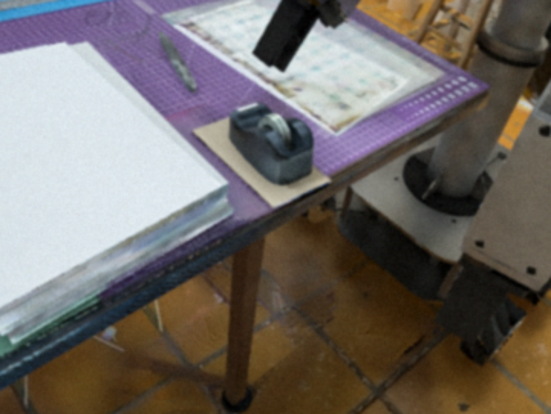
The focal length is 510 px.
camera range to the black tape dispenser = 50 centimetres
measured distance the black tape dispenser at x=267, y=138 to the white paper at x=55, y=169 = 19 centimetres
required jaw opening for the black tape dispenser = 7 centimetres
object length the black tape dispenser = 10 centimetres
